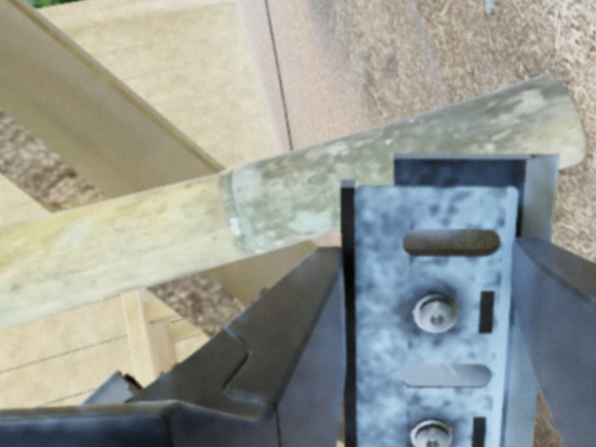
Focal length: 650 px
Prompt: how far is it the spot at (225, 424) to the round wooden pole at pixel (204, 229)
In millimeters, please. Answer in JSON.
Response: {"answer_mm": 458}

Prompt: Assess if the round wooden pole at pixel (204, 229) is at a larger distance from the camera than the spot at (197, 306). Answer in JSON.
Response: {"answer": false}

Prompt: Estimate the real-world distance between the spot at (449, 210) and the spot at (57, 116). In millimeters, please. Answer in JSON.
Response: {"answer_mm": 705}

